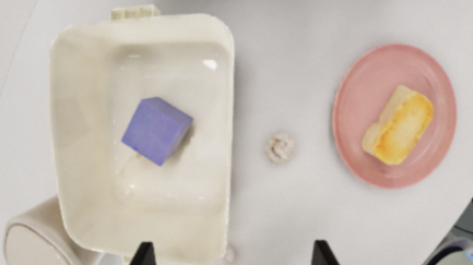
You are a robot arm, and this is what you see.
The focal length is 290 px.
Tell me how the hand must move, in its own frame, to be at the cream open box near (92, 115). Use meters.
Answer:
left 0.178 meters, up 0.057 meters and forward 0.191 meters
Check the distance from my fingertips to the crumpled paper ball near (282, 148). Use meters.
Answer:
0.210 meters
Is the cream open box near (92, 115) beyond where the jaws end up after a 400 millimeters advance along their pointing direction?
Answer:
no
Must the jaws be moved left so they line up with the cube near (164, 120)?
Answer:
yes
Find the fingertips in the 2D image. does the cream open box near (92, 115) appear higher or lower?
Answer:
higher
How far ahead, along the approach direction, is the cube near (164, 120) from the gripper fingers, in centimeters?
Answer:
17.4 centimeters
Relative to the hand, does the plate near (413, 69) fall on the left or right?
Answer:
right
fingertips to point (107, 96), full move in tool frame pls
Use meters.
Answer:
left 0.171 meters, up 0.078 meters and forward 0.227 meters
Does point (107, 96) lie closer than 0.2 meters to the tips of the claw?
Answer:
no
